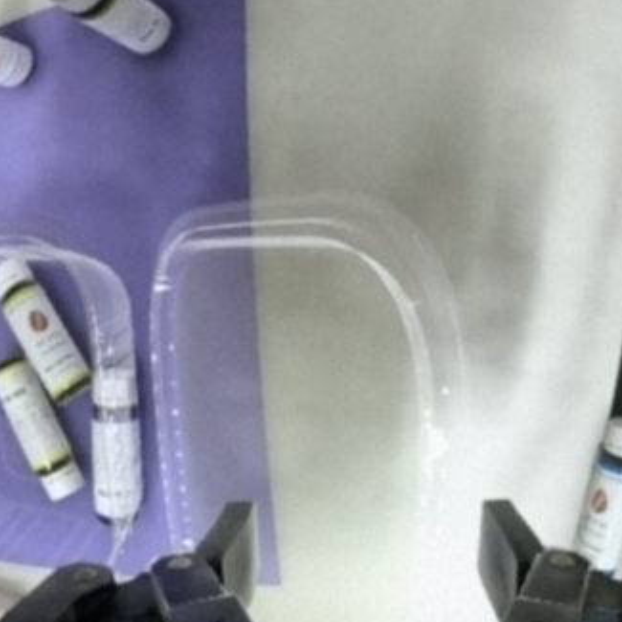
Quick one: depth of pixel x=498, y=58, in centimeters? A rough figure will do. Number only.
24
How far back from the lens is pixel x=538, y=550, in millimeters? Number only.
112
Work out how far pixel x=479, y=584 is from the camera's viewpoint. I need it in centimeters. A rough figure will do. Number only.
27
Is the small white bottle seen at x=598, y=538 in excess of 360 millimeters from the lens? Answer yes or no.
no
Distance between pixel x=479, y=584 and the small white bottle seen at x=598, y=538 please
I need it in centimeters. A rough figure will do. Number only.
7
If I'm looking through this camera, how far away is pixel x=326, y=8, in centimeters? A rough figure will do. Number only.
26
